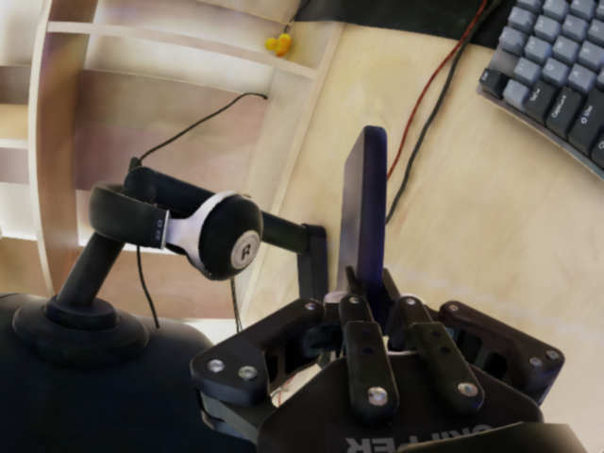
Prompt: Which one is closer up, the black cable at (477, 24) or the point at (488, 420)?
Response: The point at (488, 420).

Prompt: For this image, is the camera closer to the point at (474, 51) or not, when compared with the point at (275, 35)? Write 1 for yes and 0 for no.
Response: 1

Prompt: Identify whichever of the point at (455, 328) and the point at (14, 395) lies farther from the camera.
Response: The point at (14, 395).

Prompt: Determine the additional camera distance of the point at (9, 121) over the point at (369, 170). No need to be exact.
Response: About 10 inches.

Prompt: Please estimate how far the black cable at (477, 24) lies from the point at (369, 170). No need to be exact.
Response: About 8 inches.

